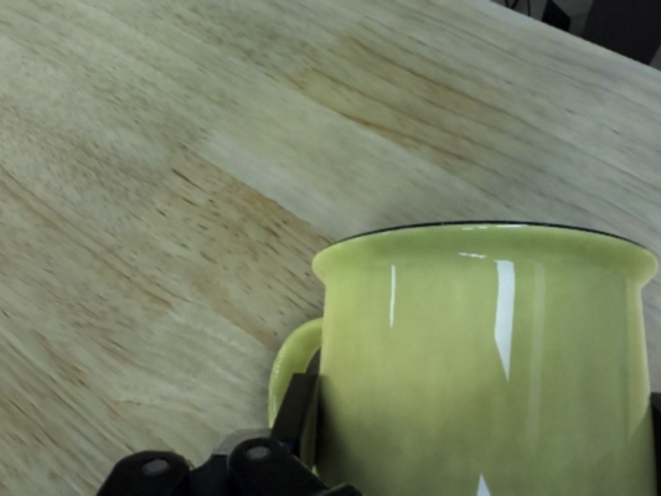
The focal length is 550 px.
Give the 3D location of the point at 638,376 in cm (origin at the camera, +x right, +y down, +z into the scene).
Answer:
(7.0, 2.9, 12.2)

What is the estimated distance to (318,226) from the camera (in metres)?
0.229

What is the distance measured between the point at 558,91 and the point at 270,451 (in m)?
0.198

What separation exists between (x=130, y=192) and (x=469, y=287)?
0.182 meters

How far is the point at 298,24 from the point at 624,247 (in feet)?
0.660

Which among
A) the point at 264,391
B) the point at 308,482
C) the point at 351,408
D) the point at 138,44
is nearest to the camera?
the point at 308,482

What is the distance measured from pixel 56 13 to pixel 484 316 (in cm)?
29.1

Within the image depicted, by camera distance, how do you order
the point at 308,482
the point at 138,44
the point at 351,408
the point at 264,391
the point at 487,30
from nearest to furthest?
the point at 308,482 < the point at 351,408 < the point at 264,391 < the point at 487,30 < the point at 138,44

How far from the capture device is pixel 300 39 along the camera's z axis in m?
0.265

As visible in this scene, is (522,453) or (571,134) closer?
(522,453)

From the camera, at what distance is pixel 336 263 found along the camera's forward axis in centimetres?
14.3

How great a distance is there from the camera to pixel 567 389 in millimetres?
111

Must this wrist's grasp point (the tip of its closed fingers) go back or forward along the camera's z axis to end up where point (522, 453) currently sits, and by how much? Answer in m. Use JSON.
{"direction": "back", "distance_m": 0.055}

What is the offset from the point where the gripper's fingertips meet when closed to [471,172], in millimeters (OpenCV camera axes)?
(19, -75, 64)

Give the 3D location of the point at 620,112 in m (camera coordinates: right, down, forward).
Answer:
(0.121, -0.057, 0.225)

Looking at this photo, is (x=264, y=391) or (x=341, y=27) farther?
(x=341, y=27)

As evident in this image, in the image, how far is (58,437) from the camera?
21.7cm

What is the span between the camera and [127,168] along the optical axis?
0.255m

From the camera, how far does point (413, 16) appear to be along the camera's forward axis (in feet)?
0.849

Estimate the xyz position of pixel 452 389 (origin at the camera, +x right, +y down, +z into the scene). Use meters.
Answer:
(0.025, 0.030, 0.113)

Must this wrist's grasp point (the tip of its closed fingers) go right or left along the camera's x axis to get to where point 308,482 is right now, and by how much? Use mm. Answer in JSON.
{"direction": "left", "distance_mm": 44}

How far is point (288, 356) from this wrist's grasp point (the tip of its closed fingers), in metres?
0.065

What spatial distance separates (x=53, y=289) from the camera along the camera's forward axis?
0.240 metres

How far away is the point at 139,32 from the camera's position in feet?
0.928

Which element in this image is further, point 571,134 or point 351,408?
point 571,134

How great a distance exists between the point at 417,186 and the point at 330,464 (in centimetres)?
13.0

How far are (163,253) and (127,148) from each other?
0.193 ft
